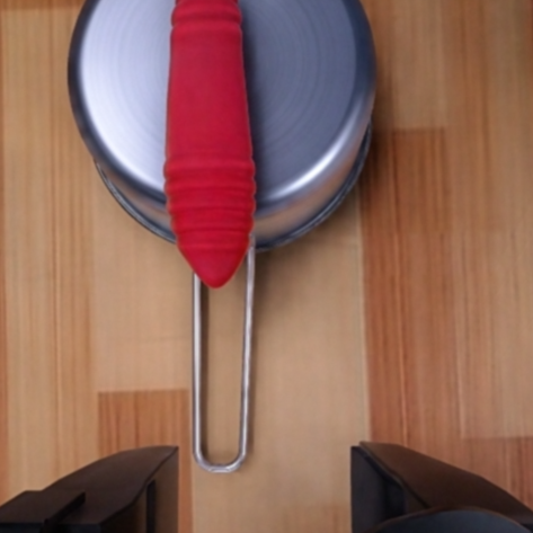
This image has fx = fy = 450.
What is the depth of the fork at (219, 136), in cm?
11.1
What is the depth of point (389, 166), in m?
0.152
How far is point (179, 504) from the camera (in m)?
0.149
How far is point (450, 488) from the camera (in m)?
0.065
